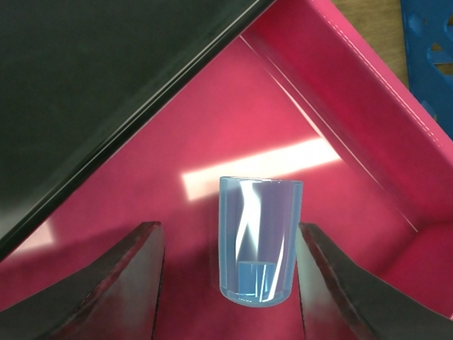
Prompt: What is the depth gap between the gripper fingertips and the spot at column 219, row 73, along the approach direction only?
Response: 4.8 centimetres.

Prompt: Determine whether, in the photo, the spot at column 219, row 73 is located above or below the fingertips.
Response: Above.

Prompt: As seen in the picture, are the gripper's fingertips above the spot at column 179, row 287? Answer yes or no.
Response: Yes.

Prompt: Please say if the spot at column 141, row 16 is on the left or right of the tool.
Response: Left.

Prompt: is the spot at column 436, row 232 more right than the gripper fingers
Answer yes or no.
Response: Yes.

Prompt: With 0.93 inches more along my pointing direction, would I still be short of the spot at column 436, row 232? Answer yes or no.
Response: No.

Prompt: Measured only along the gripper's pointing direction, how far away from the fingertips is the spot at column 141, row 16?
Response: 1.1 centimetres.

